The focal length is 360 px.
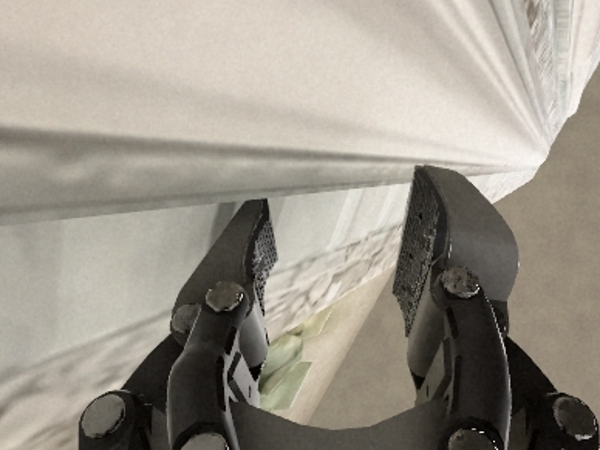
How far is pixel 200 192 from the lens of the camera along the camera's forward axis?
92mm

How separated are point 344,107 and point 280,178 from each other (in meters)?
0.028

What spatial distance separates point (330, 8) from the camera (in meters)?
0.079

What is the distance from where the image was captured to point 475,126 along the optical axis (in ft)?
0.750

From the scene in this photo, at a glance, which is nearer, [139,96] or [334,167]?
[139,96]

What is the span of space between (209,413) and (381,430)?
0.030 m

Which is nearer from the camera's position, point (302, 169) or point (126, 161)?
point (126, 161)

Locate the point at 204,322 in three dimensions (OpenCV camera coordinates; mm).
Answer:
(-19, 20, 79)

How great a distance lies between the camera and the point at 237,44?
68 millimetres

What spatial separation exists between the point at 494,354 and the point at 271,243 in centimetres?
7.2

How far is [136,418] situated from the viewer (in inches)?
3.01

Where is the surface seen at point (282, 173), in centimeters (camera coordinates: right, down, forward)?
(-0.5, -1.6, 11.3)

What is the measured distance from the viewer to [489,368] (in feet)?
0.200

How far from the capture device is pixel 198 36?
0.063 metres

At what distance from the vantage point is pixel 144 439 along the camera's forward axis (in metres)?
0.075

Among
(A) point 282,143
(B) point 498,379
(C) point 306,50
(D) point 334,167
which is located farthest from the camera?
(D) point 334,167

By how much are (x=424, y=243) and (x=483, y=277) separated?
2.0 cm

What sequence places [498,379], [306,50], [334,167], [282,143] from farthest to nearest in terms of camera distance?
[334,167] > [282,143] > [306,50] > [498,379]

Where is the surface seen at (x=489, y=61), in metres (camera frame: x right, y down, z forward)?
(0.108, -0.093, 0.197)

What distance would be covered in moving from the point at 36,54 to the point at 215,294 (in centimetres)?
5.2

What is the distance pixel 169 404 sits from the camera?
0.211ft
